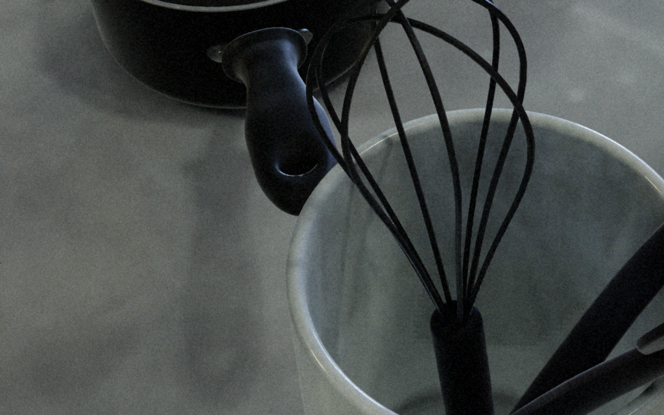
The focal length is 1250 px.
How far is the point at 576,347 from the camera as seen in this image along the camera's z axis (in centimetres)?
38.3

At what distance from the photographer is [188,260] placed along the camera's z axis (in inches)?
23.19

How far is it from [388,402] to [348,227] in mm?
136

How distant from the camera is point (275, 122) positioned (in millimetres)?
482

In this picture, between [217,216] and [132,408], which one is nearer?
[132,408]

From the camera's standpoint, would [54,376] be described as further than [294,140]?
Yes

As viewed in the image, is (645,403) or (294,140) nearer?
(645,403)

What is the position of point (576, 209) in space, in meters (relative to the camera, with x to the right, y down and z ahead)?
(0.081, 0.001, 0.414)

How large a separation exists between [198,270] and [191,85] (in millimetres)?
98

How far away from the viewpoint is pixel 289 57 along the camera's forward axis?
538 mm

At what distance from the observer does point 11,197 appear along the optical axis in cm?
61.8

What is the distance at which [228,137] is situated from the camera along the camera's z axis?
0.63m

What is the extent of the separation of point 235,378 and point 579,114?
223 millimetres

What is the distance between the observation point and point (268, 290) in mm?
576

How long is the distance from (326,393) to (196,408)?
205mm

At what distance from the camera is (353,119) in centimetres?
63.7

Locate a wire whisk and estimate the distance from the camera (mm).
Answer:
(460, 378), 427 mm

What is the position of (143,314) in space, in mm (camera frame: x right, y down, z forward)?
(-86, 49, 572)
